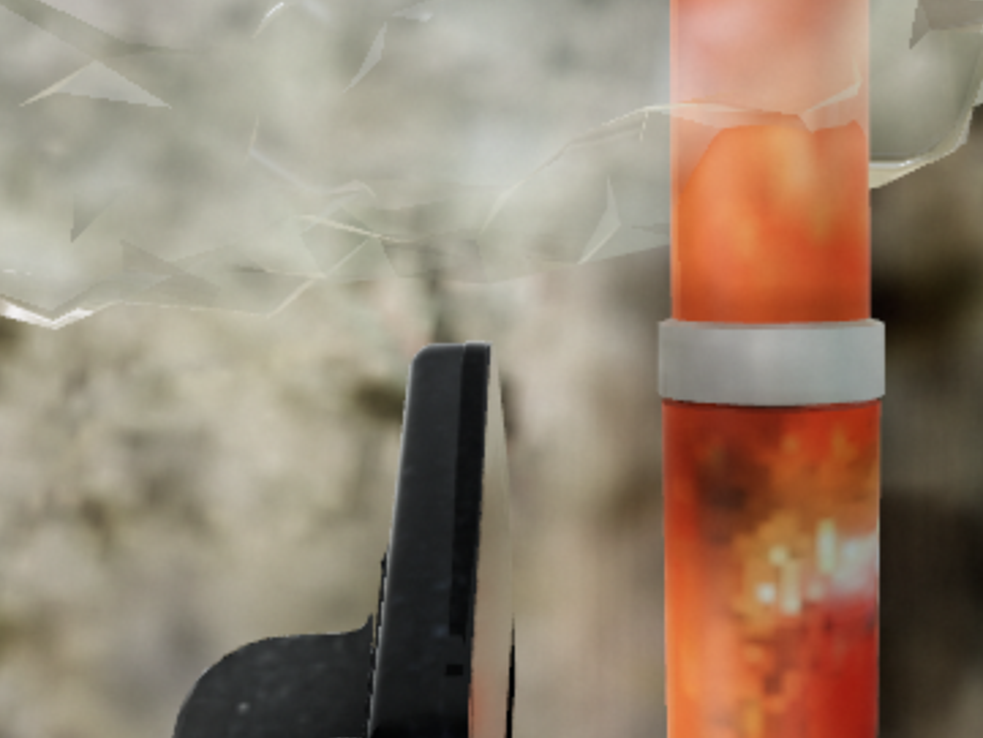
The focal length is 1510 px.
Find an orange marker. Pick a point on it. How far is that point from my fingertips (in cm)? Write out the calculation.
Where the fingertips would meet: pixel (759, 411), depth ≈ 12.8 cm
Orange marker: pixel (731, 311), depth ≈ 12.2 cm
Ahead = object depth − fingertip depth = 12.2 − 12.8 = -0.6 cm
Right of the fingertips ≈ -0.3 cm
Down from the fingertips ≈ -0.9 cm
Total distance = √(ahead² + right² + down²) = √((-0.6)² + (-0.3)² + (-0.9)²) = 1.1 cm
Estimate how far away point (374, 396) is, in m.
0.140
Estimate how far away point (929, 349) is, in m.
0.140
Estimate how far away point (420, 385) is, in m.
0.115
